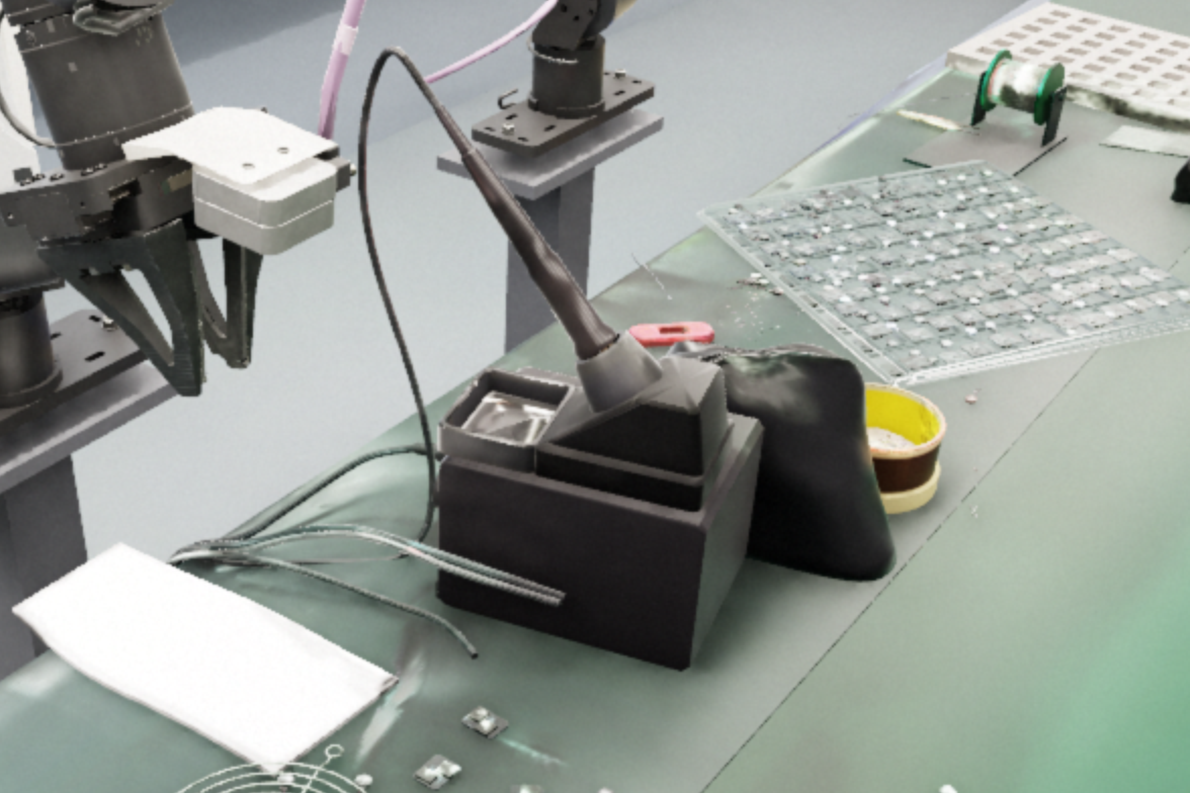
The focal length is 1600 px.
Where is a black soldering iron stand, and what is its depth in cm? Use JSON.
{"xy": [644, 454], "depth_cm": 79.2}
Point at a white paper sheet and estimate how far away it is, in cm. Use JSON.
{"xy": [302, 690], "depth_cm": 81.6}
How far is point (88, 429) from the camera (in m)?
1.016
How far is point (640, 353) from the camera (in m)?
0.794
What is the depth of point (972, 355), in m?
1.119
